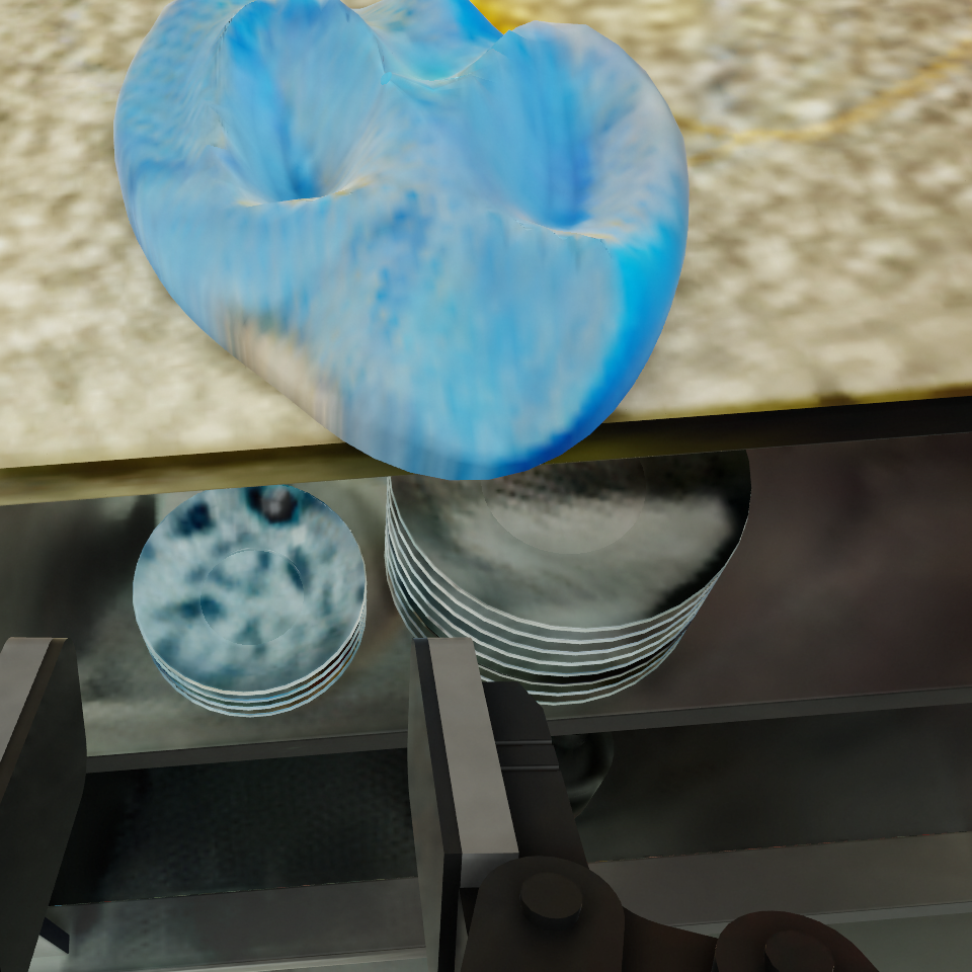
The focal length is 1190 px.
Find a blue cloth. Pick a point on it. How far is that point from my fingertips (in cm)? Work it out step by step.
Where the fingertips would meet: at (242, 729), depth ~ 13.8 cm
Blue cloth: at (464, 324), depth ~ 20.7 cm
Forward = object depth - fingertip depth = 20.7 - 13.8 = 6.9 cm
Right of the fingertips ~ 3.3 cm
Down from the fingertips ~ -5.6 cm
Distance = sqrt(forward**2 + right**2 + down**2) = sqrt(6.9**2 + 3.3**2 + (-5.6)**2) = 9.5 cm
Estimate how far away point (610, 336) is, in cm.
21.2
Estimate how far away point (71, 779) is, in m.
0.138
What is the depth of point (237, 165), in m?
0.220
